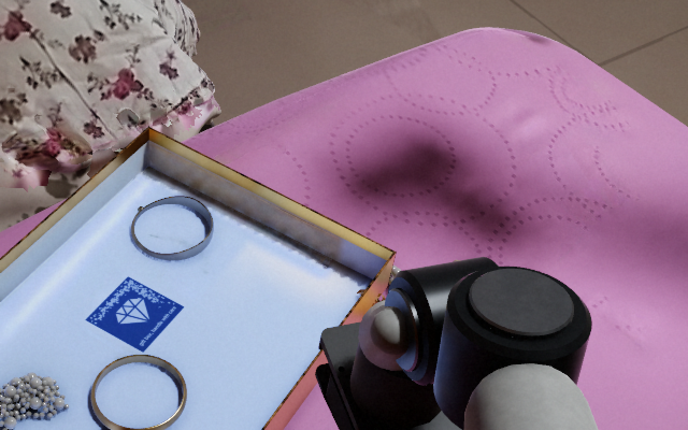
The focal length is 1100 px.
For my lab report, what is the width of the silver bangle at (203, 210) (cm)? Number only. 6.5
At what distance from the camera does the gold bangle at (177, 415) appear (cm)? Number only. 75.5
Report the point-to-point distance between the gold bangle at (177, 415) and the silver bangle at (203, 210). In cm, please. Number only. 19.7
